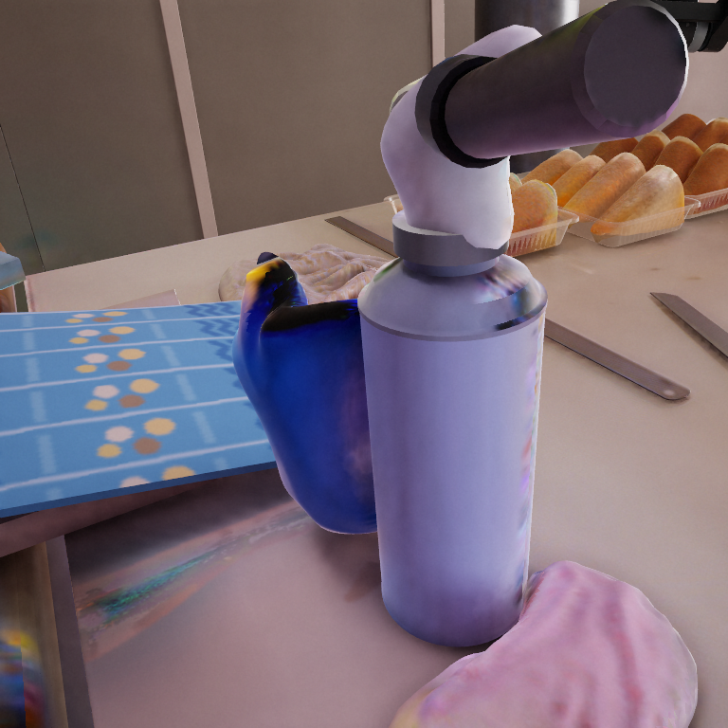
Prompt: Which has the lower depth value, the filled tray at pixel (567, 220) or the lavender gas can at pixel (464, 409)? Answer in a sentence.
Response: It's the lavender gas can.

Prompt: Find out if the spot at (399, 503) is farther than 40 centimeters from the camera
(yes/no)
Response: No.

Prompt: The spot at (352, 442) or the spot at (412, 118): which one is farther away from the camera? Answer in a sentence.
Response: The spot at (352, 442) is the more distant one.

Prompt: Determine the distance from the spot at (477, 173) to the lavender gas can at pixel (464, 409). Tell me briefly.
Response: Looks like 7.9 centimeters.

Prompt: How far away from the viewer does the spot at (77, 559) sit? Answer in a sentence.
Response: I'd say 37.0 centimeters.

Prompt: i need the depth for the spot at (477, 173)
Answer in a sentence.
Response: That's 21.6 centimeters.

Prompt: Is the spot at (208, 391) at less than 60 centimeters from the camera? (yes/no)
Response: Yes.

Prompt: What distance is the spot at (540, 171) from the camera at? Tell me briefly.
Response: 83.5 centimeters.

